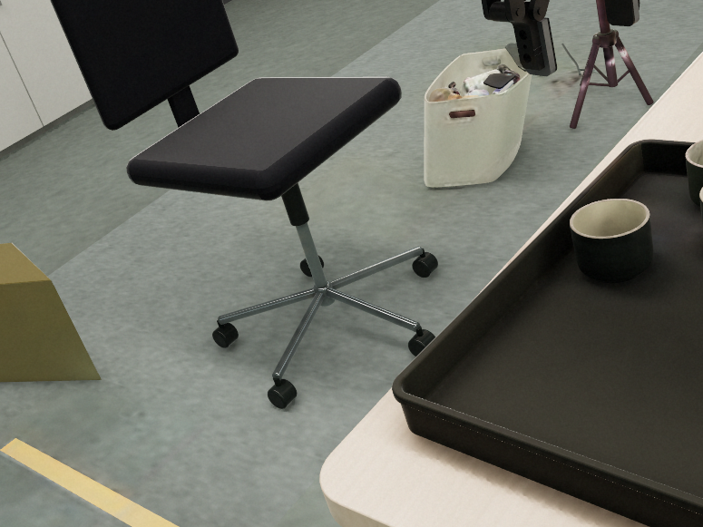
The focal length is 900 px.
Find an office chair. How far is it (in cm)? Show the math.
Pixel: (276, 132)
Opposite edges: (147, 185), (375, 77)
Size in pixels = sqrt((375 - 147)^2 + (185 - 77)^2) = 252 px
Physical size ≈ 52.8 cm
Distance from the camera = focal length * physical size / size in pixels = 900 * 52.8 / 252 = 188.6 cm
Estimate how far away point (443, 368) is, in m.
0.622
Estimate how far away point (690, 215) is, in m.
0.713
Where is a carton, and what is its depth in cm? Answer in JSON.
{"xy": [20, 304], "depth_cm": 213.8}
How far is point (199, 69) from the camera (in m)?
2.009
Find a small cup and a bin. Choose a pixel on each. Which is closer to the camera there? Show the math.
Small cup: pixel (617, 231), depth ≈ 69.5 cm
Bin: pixel (470, 120), depth ≈ 233.2 cm
Compare the depths: 69.5 < 233.2
Closer to the camera: small cup
